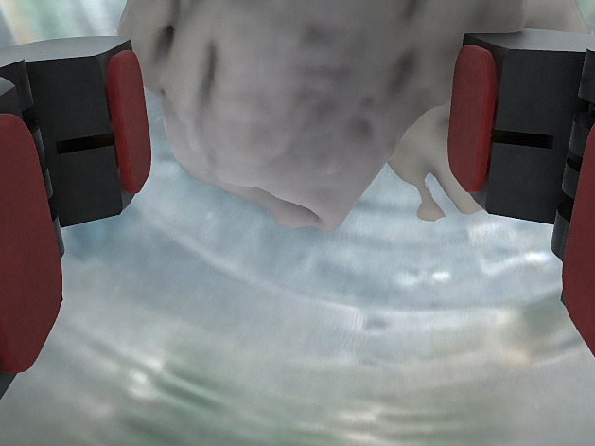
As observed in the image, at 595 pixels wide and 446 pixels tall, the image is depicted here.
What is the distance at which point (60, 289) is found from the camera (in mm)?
96

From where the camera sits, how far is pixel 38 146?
0.113m

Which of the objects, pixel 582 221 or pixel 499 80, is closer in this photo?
pixel 582 221

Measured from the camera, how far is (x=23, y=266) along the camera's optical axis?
0.264ft

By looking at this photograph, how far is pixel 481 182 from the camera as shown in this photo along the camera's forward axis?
136mm

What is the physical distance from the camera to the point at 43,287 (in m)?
0.088

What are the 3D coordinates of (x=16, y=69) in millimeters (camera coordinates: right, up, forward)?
(-52, 28, 105)

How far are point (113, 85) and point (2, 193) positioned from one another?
62 mm

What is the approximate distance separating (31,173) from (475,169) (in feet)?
0.314

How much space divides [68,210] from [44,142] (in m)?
0.017

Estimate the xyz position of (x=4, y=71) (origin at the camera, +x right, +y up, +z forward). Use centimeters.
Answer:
(-5.2, 2.7, 10.0)

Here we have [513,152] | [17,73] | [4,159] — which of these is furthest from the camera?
[513,152]

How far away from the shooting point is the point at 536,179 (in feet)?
0.417

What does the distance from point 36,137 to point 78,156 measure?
0.058 ft

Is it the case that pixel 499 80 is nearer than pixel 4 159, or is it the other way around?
pixel 4 159

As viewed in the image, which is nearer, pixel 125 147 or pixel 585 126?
pixel 585 126

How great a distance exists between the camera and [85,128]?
0.422ft

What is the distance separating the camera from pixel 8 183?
7.7 cm

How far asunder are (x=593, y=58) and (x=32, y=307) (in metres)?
0.103

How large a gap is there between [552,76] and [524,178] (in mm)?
23

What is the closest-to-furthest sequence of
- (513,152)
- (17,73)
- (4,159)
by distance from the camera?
(4,159)
(17,73)
(513,152)

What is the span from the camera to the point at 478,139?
0.132 m

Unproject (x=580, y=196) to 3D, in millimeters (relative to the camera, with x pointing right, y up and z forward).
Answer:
(44, 4, 87)
